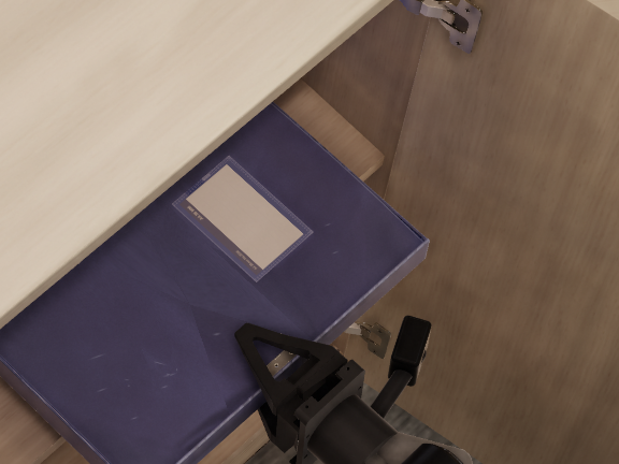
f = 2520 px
Distance, pixel x=227, y=155 to pixel x=149, y=197?
(1) 0.66 m
(2) 0.43 m
Answer: 2
Compare pixel x=254, y=93 with pixel x=240, y=149: which one is closer to the camera?
(1) pixel x=240, y=149
(2) pixel x=254, y=93
Answer: 2
How far is pixel x=240, y=149 away from pixel x=154, y=163?
(1) 0.89 m
(2) 0.43 m
Answer: 2
Tell me which of pixel x=149, y=197 and pixel x=336, y=450 is more distant from the lens.
(1) pixel x=336, y=450
(2) pixel x=149, y=197
Answer: 1
pixel x=154, y=163 vs pixel x=227, y=155, which is further away
(1) pixel x=154, y=163
(2) pixel x=227, y=155
Answer: 2
How much distance separates the camera from pixel x=245, y=247?
(1) 3.42 m
(2) 1.99 m
(3) 5.88 m
Answer: 2
How long would a straight line from pixel x=336, y=450 to pixel x=245, y=247 be?
(1) 0.37 m
(2) 0.19 m
(3) 0.26 m
Answer: 2
